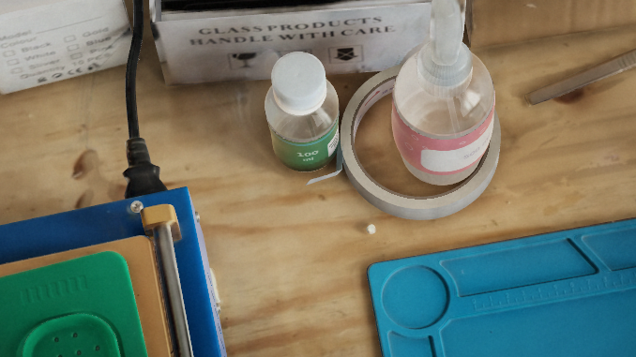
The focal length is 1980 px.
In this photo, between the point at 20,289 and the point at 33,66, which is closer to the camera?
the point at 20,289

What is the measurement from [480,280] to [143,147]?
22.1 cm

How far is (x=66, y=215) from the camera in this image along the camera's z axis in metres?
1.144

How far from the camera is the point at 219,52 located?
1.227m

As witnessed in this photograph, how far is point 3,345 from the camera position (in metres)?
1.084

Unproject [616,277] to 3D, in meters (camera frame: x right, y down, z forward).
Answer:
(0.182, 0.061, 1.203)

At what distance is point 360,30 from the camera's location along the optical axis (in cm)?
121.1

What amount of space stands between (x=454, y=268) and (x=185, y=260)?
17.9cm

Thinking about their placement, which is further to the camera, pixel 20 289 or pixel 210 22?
pixel 210 22

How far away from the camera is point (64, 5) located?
1187mm

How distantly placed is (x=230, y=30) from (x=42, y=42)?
0.391 feet

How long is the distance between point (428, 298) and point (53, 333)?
244mm

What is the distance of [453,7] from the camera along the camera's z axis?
3.572 feet

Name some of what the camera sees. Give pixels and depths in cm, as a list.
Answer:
- blue screen separator machine [163,244]: 110.4 cm
- white tape roll [371,86]: 124.2 cm
- black power cord [132,102]: 120.2 cm

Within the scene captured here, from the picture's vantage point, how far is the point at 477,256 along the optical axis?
1.214 metres

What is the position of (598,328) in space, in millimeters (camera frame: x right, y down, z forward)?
(170, 91, 1194)

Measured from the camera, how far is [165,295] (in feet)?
3.590

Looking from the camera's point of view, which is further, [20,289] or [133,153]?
[133,153]
